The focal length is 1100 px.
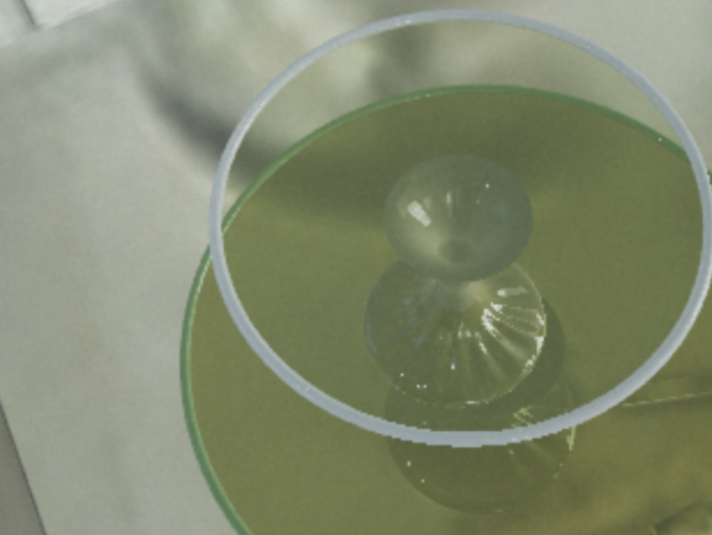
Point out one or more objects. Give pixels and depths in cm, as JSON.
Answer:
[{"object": "glass cake stand", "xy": [475, 197], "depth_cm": 43.7}]

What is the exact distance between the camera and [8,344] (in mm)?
670

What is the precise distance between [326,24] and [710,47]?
10.46 inches

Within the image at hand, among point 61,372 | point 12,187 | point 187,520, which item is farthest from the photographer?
point 12,187

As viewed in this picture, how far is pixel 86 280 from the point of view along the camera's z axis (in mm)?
688

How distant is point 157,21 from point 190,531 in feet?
1.205

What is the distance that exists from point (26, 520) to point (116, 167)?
0.243m

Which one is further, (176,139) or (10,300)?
(176,139)

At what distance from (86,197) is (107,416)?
0.153m

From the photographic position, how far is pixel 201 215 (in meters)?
0.705

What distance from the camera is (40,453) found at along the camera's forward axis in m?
0.637

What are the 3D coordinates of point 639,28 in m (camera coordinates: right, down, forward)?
(0.196, -0.165, 0.756)

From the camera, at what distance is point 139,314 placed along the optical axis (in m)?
0.674

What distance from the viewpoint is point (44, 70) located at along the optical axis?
30.28 inches

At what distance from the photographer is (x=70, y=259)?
2.282 ft

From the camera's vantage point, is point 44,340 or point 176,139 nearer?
point 44,340

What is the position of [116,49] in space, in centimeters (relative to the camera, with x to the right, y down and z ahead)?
(-17.0, -15.4, 77.4)

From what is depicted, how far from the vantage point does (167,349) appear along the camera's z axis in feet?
2.174
